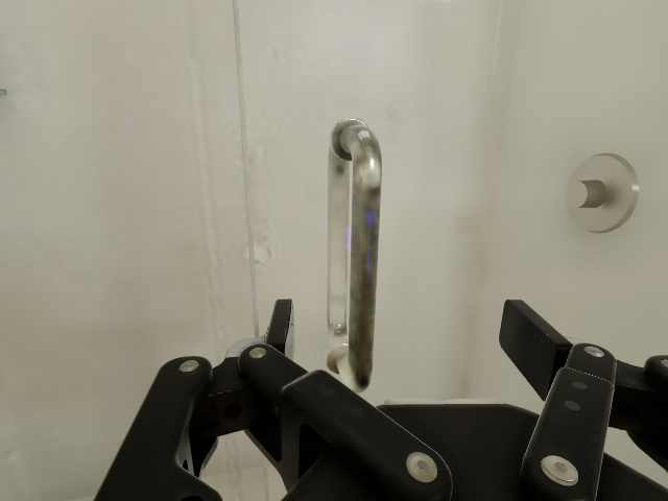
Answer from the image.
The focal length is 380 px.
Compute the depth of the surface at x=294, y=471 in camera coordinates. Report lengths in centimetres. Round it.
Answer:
Measured from the camera, the surface at x=294, y=471 is 9 cm away.
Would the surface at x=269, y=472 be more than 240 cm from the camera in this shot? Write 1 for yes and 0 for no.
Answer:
0
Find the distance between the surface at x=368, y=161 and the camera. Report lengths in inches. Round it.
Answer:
The range from the camera to the surface at x=368, y=161 is 10 in.
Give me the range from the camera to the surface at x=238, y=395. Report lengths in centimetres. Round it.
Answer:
Along the camera's viewing axis, the surface at x=238, y=395 is 11 cm out.
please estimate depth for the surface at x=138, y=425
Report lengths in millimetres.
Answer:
The range from the camera to the surface at x=138, y=425 is 83 mm.
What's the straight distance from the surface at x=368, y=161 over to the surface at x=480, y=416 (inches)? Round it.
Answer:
Measured in 3D, the distance from the surface at x=368, y=161 to the surface at x=480, y=416 is 8 in.
